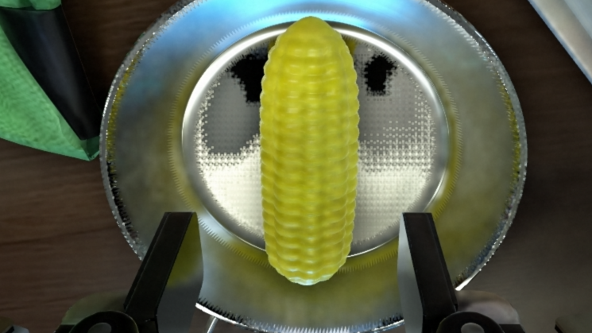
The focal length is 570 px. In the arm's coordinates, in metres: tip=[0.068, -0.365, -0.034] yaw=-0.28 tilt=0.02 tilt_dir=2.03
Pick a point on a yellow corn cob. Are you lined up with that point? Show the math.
Yellow corn cob: at (301, 120)
Going straight down, the gripper lands at: (304, 181)
Gap right in the picture ~ 0.000 m
Gap up in the picture ~ 0.020 m
Picture right, in the arm's axes = (cos(yaw), sin(yaw)) = (cos(-0.28), sin(-0.28)) = (0.961, -0.276)
Picture up, in the arm's axes = (-sin(yaw), cos(yaw)) = (0.276, 0.961)
Move = gap right * picture right + gap up * picture up = 0.000 * (0.961, -0.276) + 0.020 * (0.276, 0.961) = (0.006, 0.019) m
Goal = tip + move = (0.068, -0.365) + (0.006, 0.019) = (0.074, -0.346) m
Length of the move = sqrt(0.006**2 + 0.019**2) = 0.01992 m
Lined up (within 0.02 m)? 0.01992 < 0.02, so yes
